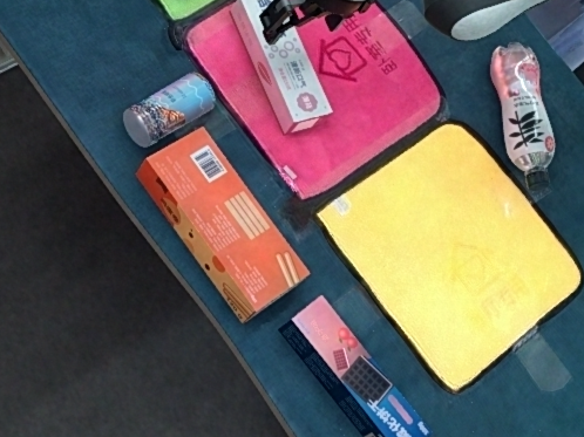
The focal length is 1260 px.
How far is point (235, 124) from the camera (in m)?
1.63
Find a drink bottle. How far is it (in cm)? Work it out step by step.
Pixel: (525, 114)
Opposite edges: (509, 43), (536, 170)
Apparent size = √((536 - 509)² + (170 - 43)²) = 130 px
Physical size ≈ 18.9 cm
Depth = focal length × physical size / apparent size = 1260 × 18.9 / 130 = 183.2 cm
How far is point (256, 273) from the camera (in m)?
1.49
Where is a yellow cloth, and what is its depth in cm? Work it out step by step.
Pixel: (472, 219)
Opposite edges: (394, 152), (497, 364)
Apparent size = √((497 - 394)² + (364 - 152)²) = 236 px
Physical size ≈ 30.6 cm
Depth = focal length × physical size / apparent size = 1260 × 30.6 / 236 = 163.4 cm
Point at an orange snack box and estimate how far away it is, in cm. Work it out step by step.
Pixel: (183, 185)
Opposite edges: (167, 146), (277, 299)
Apparent size = √((277 - 167)² + (299 - 146)²) = 188 px
Physical size ≈ 22.6 cm
Depth = focal length × physical size / apparent size = 1260 × 22.6 / 188 = 151.5 cm
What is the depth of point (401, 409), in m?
1.49
